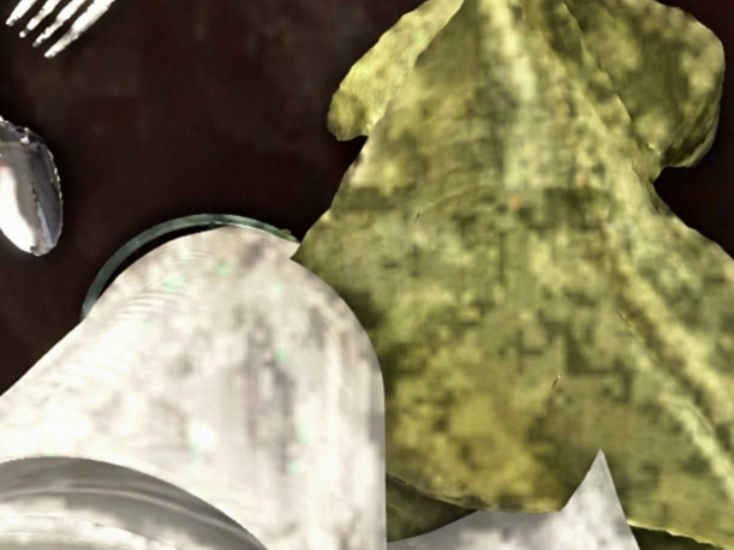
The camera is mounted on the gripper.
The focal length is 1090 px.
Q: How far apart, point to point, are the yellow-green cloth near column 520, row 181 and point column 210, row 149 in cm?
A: 14.1 centimetres
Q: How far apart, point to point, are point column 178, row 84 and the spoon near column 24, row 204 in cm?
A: 8.3 centimetres
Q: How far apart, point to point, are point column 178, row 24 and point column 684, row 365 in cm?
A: 24.6 centimetres
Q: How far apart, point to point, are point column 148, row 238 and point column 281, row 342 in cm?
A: 16.2 centimetres
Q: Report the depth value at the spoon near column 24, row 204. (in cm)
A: 47.1 centimetres
